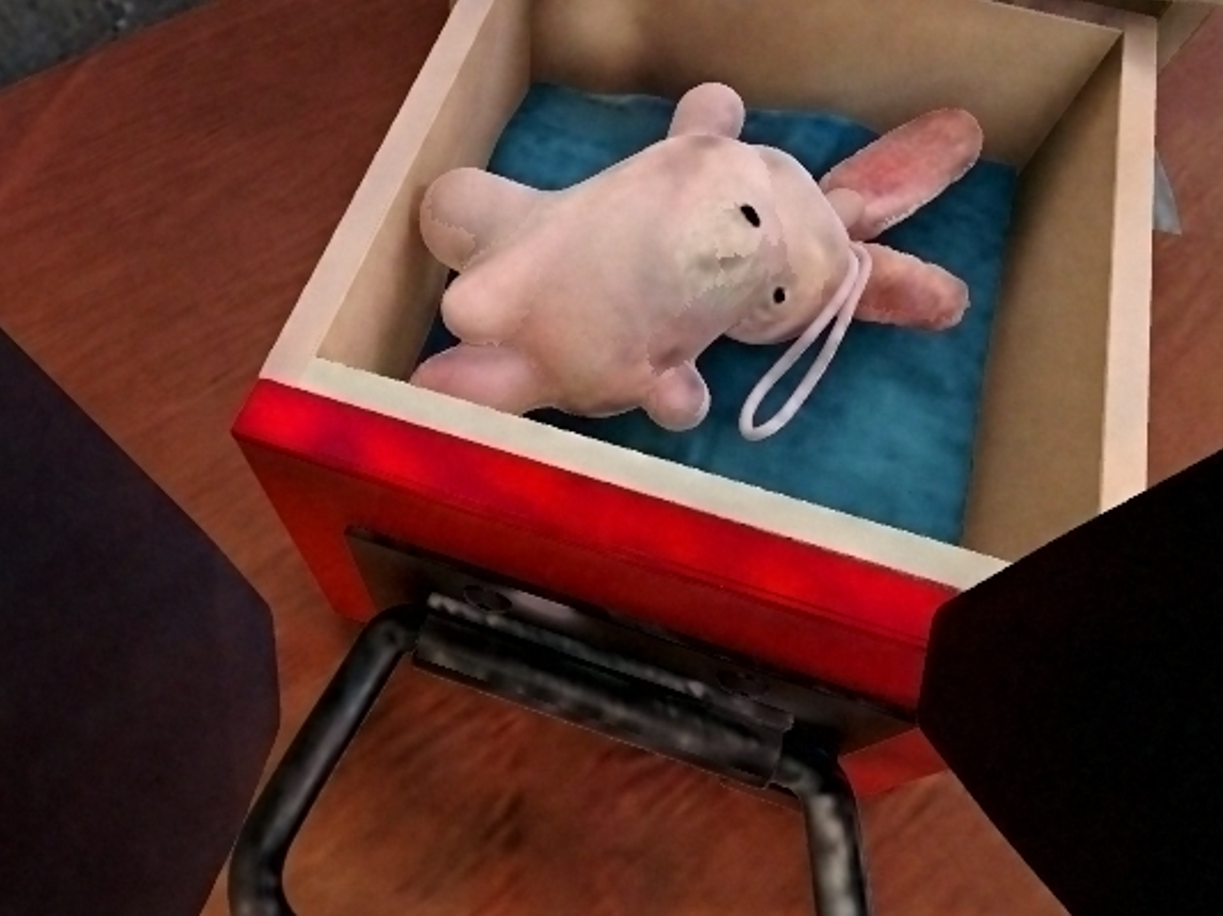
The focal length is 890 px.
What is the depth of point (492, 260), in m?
0.14
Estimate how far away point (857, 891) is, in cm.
12.8
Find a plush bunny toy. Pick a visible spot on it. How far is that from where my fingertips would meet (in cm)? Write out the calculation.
Where the fingertips would meet: at (601, 661), depth ~ 7.8 cm
Plush bunny toy: at (526, 290), depth ~ 13.5 cm
Forward = object depth - fingertip depth = 13.5 - 7.8 = 5.7 cm
Right of the fingertips ~ -0.4 cm
Down from the fingertips ~ -4.3 cm
Total distance = sqrt(forward**2 + right**2 + down**2) = sqrt(5.7**2 + (-0.4)**2 + (-4.3)**2) = 7.2 cm
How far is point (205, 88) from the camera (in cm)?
26.3
